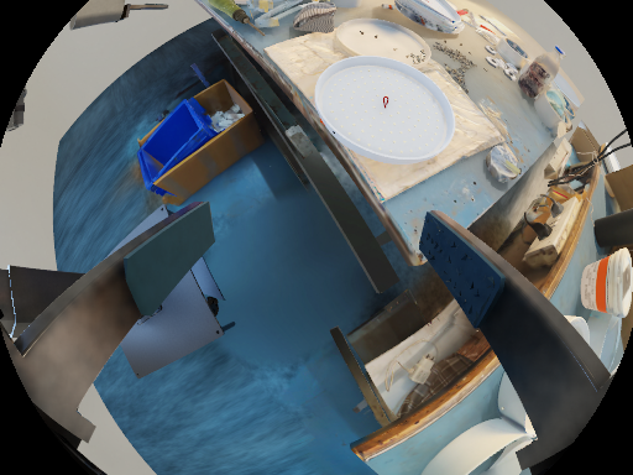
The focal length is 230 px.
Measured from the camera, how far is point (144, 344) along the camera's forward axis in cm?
67.6

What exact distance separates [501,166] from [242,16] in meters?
0.542

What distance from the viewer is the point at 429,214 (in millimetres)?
88

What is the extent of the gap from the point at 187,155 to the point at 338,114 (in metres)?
0.846

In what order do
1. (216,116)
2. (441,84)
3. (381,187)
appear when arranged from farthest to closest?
(216,116)
(441,84)
(381,187)

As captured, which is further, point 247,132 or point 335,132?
point 247,132

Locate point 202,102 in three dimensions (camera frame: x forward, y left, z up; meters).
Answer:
(0.951, 0.610, 0.722)

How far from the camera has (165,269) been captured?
2.41 inches

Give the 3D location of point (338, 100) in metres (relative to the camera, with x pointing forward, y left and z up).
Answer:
(0.239, -0.026, 0.165)

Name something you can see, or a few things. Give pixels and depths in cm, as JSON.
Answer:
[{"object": "round shallow white tray", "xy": [388, 128], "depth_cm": 23.2}, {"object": "clear bottle", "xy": [524, 87], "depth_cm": 27.0}, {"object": "cardboard box", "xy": [240, 130], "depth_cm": 90.9}]

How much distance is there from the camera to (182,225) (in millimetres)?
71

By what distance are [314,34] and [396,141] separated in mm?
276

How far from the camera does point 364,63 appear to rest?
0.249 m

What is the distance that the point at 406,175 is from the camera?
0.784 ft

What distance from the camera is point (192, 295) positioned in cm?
71.2

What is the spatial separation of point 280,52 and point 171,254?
0.374 metres

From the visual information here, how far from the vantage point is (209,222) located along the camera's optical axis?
0.306 feet

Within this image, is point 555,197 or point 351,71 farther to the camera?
point 555,197
